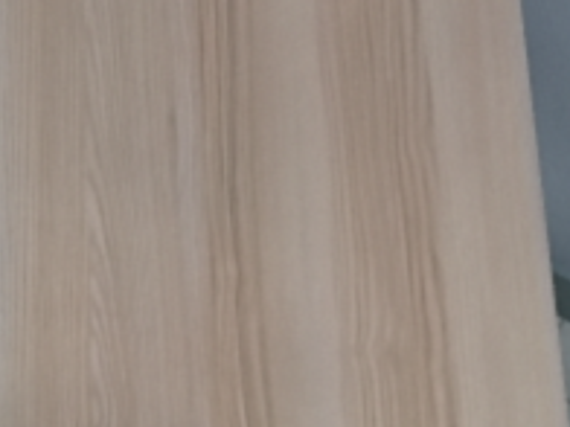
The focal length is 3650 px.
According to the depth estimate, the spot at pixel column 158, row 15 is 8.8 ft from the camera.
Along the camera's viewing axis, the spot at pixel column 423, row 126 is 8.6 ft out.
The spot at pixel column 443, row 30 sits 8.8 ft from the camera.
